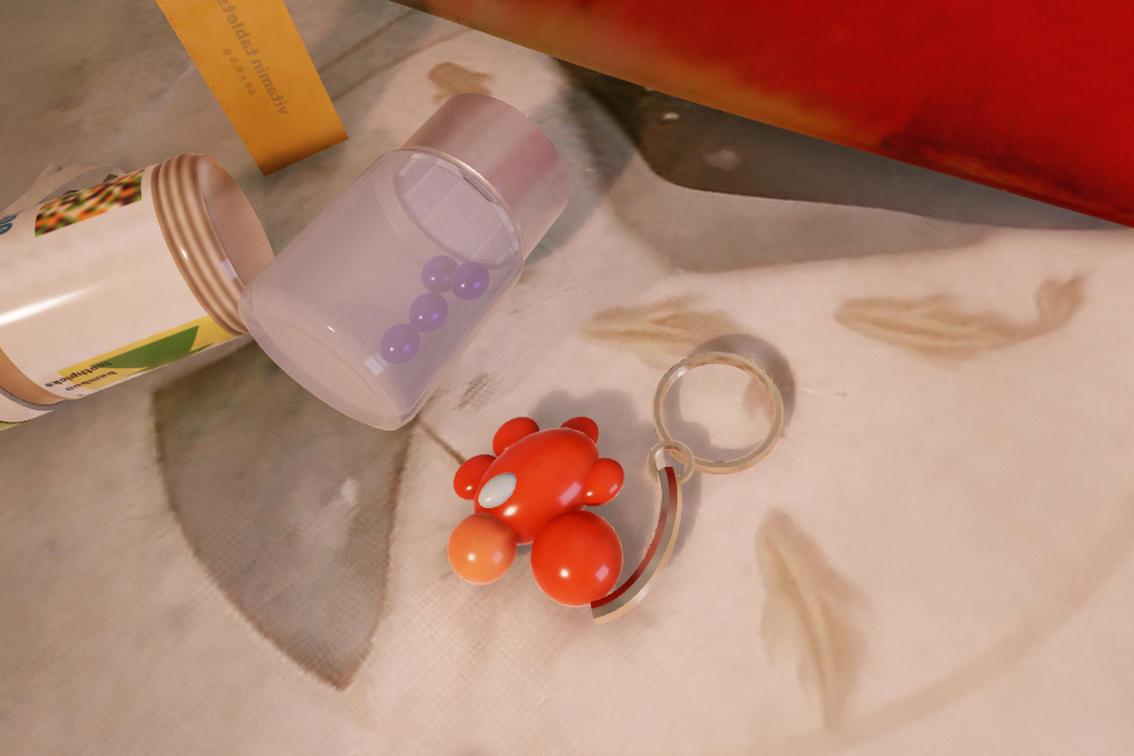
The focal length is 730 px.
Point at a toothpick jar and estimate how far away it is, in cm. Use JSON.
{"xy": [114, 254], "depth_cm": 14.8}
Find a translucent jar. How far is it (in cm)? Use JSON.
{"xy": [387, 291], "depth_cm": 13.2}
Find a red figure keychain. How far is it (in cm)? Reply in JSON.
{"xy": [530, 468], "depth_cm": 12.7}
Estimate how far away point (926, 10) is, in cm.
15.3
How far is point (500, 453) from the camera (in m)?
0.139
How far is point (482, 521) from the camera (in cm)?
12.4
